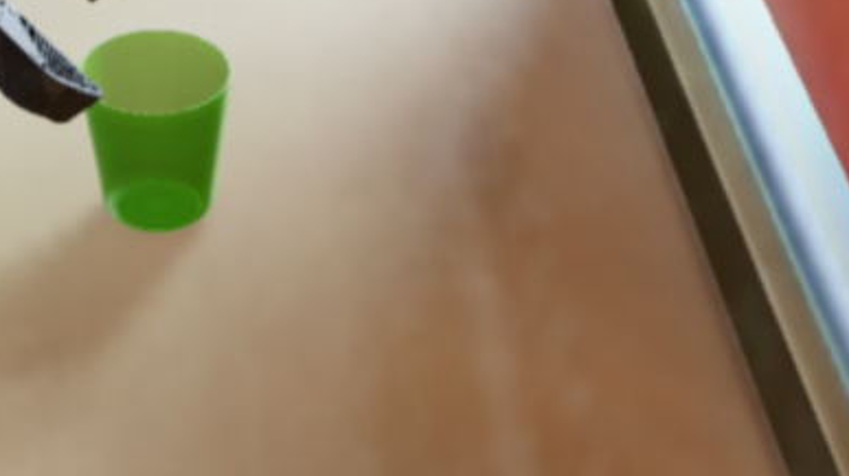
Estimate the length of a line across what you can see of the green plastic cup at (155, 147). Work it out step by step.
True size ≈ 10.4 cm
Opposite edges: (155, 31), (155, 232)
Apparent size = 232 - 31 = 201 px
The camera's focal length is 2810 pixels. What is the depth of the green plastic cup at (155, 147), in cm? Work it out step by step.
Distance = focal length * true size / apparent size = 2810 * 10.4 / 201 = 145.4 cm
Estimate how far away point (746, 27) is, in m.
1.498
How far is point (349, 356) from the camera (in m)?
1.360
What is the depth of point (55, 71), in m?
1.346
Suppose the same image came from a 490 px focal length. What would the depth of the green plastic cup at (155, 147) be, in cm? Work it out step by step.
Distance = focal length * true size / apparent size = 490 * 10.4 / 201 = 25.4 cm
